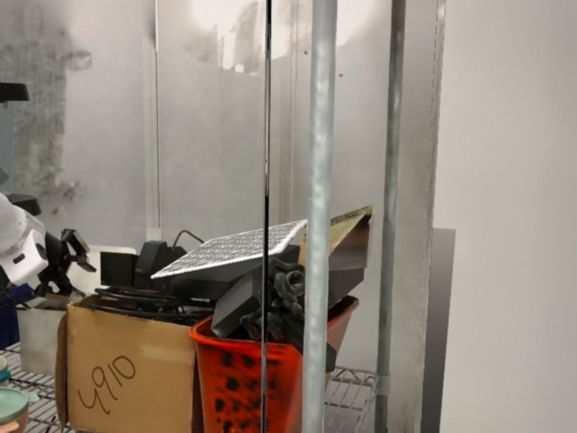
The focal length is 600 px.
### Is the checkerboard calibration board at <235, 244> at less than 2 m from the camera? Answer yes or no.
yes

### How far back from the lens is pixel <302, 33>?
1.77 m

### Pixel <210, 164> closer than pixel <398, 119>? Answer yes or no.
no

